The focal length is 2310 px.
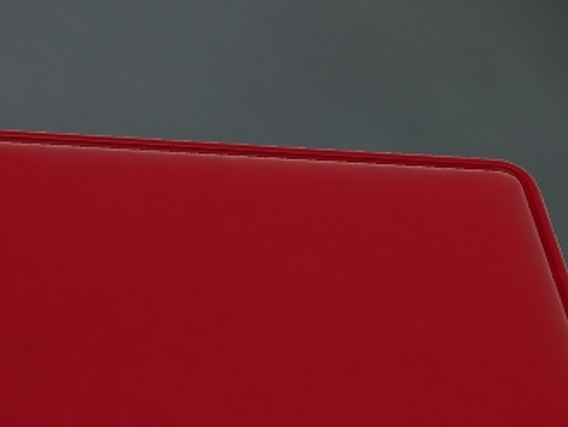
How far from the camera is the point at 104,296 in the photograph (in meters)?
0.323

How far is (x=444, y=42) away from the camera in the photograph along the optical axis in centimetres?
51.5

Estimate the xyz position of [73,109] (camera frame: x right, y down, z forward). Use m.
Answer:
(-0.043, -0.021, 0.470)

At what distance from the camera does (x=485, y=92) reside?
50.6 cm

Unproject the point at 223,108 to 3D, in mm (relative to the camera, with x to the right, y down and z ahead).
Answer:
(-13, -22, 481)

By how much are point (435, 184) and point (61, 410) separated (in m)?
0.080

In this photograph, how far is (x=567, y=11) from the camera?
53.4 cm

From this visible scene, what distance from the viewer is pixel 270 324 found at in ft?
1.071

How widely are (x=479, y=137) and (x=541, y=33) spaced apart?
43 millimetres

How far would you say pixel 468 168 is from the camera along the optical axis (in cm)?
36.9

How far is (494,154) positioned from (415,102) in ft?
0.068

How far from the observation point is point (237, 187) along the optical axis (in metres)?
0.346

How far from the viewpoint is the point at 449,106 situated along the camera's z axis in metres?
0.499

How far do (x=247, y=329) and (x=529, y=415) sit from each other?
41mm

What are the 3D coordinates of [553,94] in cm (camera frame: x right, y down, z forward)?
(5.9, -2.6, 51.1)

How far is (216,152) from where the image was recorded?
14.07 inches
